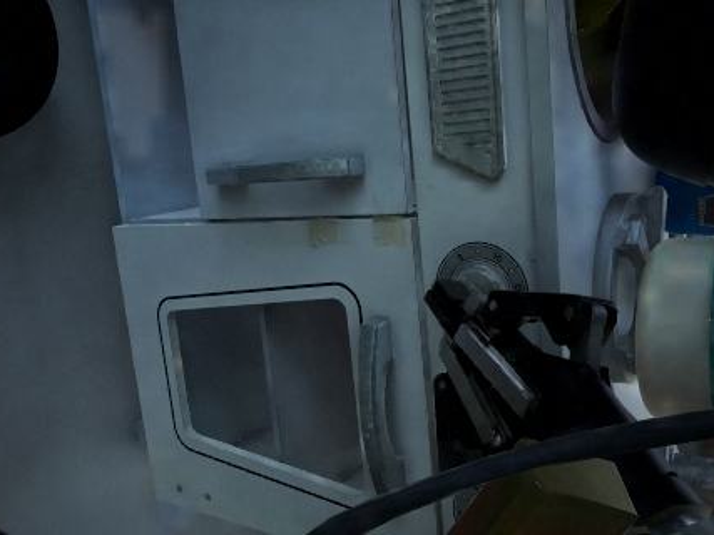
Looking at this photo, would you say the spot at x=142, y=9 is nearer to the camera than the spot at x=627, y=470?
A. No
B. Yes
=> A.
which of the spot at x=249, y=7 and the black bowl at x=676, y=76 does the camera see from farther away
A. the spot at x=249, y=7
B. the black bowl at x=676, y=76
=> A.
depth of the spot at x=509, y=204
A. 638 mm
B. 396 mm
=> B.
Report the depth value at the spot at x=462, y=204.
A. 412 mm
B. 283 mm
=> A.
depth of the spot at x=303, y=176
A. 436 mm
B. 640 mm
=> A.
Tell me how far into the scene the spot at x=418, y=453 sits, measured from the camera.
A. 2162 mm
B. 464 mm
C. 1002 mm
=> B.
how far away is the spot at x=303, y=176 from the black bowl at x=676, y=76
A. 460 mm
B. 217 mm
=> B.
